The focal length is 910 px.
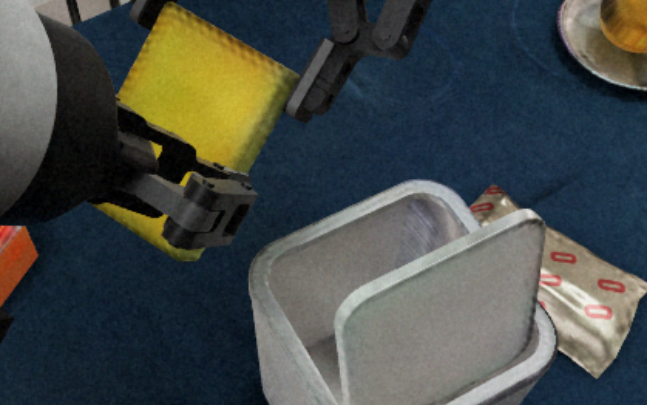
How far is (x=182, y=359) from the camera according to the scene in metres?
0.66

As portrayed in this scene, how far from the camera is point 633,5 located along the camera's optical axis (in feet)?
2.56

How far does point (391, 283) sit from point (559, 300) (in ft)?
1.01

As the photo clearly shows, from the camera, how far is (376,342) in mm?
431

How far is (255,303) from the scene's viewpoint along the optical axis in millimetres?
504

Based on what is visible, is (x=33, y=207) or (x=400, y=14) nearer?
(x=33, y=207)

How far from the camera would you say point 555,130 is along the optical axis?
0.79 meters

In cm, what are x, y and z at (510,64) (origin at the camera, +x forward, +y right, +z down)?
(82.8, 16.9, -12.5)

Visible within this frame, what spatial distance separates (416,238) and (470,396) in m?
0.15

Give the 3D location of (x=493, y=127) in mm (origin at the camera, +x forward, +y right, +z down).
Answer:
(788, 146, -64)

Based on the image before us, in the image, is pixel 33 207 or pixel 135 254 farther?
pixel 135 254

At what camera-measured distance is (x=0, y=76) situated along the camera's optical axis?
24.3 cm

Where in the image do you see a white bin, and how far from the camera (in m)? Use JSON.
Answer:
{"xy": [382, 326], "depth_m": 0.426}

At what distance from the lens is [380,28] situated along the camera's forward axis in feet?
1.30

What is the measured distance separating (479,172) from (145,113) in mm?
395

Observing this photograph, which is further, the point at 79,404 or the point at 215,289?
the point at 215,289

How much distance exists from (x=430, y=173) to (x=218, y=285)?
20.0 centimetres

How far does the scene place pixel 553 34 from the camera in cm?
85.0
